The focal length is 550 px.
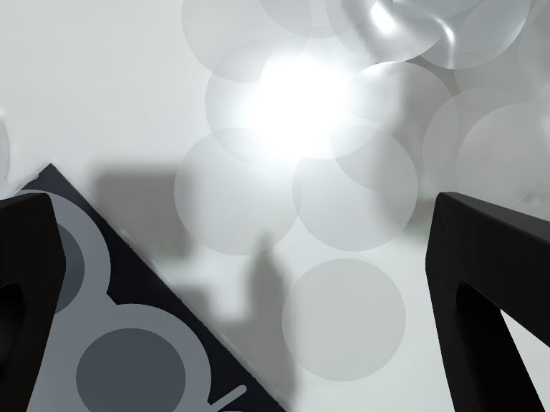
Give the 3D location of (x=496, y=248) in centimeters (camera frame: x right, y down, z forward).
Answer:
(2.5, 0.5, 6.1)

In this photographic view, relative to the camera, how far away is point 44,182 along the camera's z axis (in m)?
0.260

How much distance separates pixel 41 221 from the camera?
0.261 feet

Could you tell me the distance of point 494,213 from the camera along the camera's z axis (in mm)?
64

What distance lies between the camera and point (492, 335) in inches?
2.82

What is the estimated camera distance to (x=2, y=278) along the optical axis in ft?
0.223

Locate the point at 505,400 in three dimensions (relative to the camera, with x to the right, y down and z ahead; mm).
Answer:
(28, 24, 67)

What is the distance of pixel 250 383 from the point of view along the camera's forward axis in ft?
0.892

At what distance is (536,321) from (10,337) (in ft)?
0.205

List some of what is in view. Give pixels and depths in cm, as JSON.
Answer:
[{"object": "clear disc", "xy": [415, 158], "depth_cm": 26.7}, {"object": "black board", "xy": [145, 287], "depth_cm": 26.6}, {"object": "translucent disc", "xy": [352, 305], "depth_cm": 27.2}]

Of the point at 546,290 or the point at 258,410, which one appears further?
the point at 258,410

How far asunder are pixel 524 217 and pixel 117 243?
228 millimetres

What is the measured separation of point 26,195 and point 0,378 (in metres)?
0.025

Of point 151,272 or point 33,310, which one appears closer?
point 33,310

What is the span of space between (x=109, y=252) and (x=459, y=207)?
219 mm

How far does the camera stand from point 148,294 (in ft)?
0.874

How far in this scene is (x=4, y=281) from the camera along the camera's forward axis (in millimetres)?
69

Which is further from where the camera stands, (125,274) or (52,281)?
(125,274)
